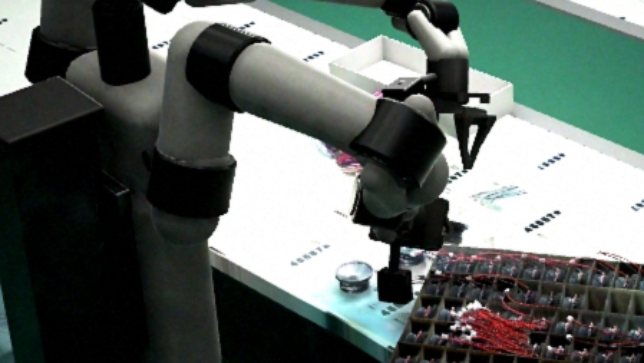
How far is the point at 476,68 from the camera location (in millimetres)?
3279

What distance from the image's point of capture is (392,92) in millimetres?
2442

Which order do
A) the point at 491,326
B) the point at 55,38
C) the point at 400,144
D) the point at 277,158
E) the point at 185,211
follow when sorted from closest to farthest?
1. the point at 400,144
2. the point at 185,211
3. the point at 55,38
4. the point at 491,326
5. the point at 277,158

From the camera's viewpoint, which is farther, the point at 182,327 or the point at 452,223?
the point at 452,223

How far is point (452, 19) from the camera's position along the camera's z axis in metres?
2.524

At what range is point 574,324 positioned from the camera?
2.476 metres

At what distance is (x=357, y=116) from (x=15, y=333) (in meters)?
0.590

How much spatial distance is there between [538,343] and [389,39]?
93.5 centimetres

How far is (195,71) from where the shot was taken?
6.737 feet

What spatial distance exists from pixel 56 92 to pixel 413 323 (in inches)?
24.32

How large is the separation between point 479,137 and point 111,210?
543 millimetres

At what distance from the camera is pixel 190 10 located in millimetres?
3540

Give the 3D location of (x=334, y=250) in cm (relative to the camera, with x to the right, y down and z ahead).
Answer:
(1.9, 10.2, 278.0)

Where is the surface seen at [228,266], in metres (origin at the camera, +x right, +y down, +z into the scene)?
(-0.138, 0.125, 2.781)

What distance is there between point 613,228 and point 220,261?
1.916ft

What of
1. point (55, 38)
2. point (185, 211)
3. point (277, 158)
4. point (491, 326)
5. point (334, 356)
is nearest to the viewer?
point (185, 211)

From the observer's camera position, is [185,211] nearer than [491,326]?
Yes

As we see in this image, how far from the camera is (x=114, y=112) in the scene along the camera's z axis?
85.87 inches

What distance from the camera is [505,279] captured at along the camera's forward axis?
8.467ft

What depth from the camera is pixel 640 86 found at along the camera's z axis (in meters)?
3.181

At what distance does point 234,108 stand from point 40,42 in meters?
0.356

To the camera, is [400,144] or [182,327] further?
[182,327]

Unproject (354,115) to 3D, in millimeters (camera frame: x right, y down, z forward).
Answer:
(34, -69, 1962)
